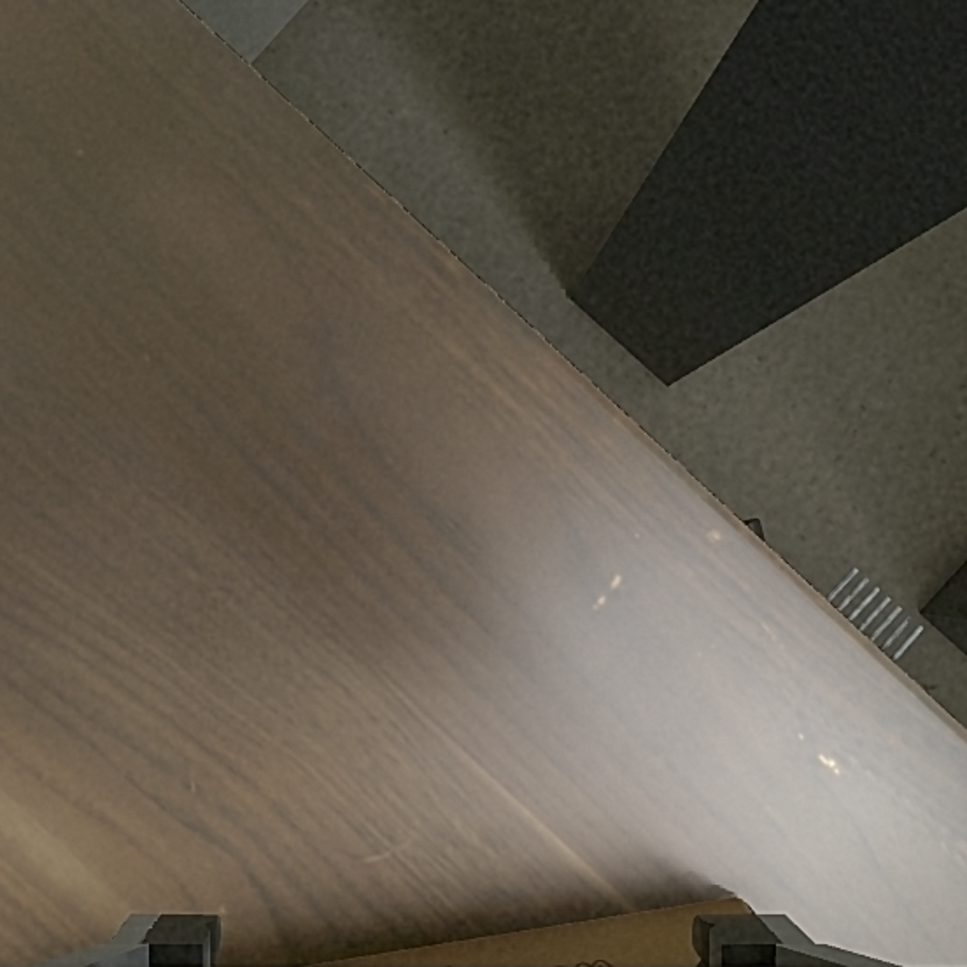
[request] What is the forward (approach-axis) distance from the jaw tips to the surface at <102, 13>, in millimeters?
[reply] 158 millimeters
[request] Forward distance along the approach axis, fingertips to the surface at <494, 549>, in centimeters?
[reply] 15.6 centimeters
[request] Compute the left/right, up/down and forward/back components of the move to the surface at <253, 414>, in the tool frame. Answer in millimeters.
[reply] left: 55 millimeters / up: 108 millimeters / forward: 157 millimeters
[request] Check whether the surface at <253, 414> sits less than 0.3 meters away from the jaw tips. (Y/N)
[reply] Y
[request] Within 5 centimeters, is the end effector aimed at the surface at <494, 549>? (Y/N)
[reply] N
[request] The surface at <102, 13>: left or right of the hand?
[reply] left
